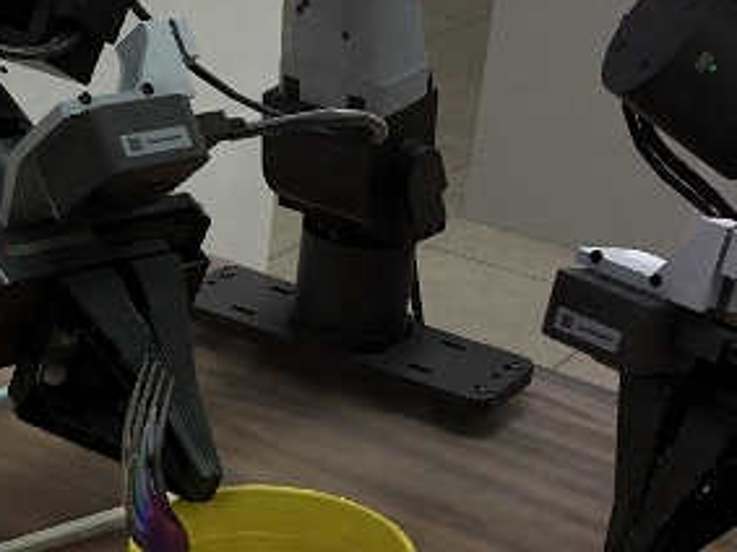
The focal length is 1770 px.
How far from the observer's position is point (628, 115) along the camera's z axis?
674 millimetres

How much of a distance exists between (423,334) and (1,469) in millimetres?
258

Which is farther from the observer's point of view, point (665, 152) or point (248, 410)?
point (248, 410)

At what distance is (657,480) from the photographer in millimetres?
624

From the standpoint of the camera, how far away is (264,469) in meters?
0.853

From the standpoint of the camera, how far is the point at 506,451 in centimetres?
90.2

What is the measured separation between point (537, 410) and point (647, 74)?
1.204 feet

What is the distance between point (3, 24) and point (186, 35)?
10.3 centimetres

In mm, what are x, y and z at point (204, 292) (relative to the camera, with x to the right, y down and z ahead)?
(-92, 9, 992)

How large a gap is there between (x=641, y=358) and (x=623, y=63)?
121 mm

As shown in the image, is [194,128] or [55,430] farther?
[55,430]

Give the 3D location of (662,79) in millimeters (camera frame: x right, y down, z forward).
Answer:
(101, -67, 612)

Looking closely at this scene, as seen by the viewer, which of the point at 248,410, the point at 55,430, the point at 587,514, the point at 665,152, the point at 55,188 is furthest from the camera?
the point at 248,410

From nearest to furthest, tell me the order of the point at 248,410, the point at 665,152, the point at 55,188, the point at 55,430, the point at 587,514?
1. the point at 55,188
2. the point at 55,430
3. the point at 665,152
4. the point at 587,514
5. the point at 248,410

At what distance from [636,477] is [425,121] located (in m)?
0.323

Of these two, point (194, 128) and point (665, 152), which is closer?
point (194, 128)

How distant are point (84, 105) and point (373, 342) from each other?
0.405 m

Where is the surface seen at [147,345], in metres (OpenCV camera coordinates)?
(-0.073, 0.023, 0.586)

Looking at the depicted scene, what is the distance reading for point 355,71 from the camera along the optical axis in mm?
859

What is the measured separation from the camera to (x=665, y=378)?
2.055 feet

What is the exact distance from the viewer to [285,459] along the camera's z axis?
0.866 metres

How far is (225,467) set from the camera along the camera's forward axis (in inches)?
33.49

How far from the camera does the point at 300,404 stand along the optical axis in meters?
0.926
